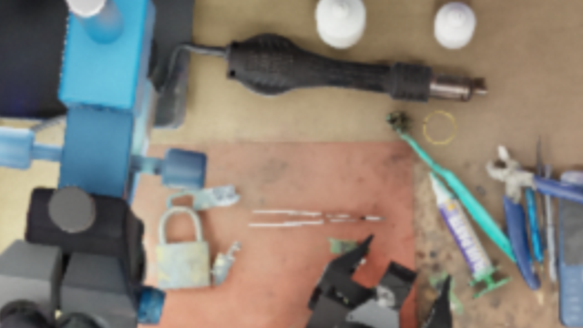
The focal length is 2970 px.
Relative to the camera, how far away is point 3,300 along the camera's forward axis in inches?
90.95

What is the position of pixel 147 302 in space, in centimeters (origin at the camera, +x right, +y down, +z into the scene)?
(-11.4, 10.9, 234.4)

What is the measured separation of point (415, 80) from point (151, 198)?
0.25 meters

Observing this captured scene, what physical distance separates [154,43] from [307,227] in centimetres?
20.8

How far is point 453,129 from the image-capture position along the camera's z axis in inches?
102.16

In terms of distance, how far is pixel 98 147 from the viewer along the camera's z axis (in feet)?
7.87

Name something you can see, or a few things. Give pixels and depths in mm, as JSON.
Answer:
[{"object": "white bottle", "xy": [349, 32], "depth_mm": 2531}, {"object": "padlock", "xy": [176, 273], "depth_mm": 2567}, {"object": "blue pliers", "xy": [519, 229], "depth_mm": 2569}, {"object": "stereo microscope", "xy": [63, 29], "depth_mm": 2593}, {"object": "black hot air gun", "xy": [278, 69], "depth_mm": 2568}, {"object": "flux paste syringe", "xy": [482, 269], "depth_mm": 2564}]

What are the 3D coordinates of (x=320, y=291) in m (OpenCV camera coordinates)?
(0.024, 0.107, 2.487)

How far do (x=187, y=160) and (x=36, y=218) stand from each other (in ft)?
0.57

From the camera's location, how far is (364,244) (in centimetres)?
251.4

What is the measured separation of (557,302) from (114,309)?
0.46 metres

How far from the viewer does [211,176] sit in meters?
2.59

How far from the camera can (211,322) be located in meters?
2.58

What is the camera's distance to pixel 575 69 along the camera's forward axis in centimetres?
259.7

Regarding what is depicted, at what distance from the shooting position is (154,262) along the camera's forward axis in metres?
2.59
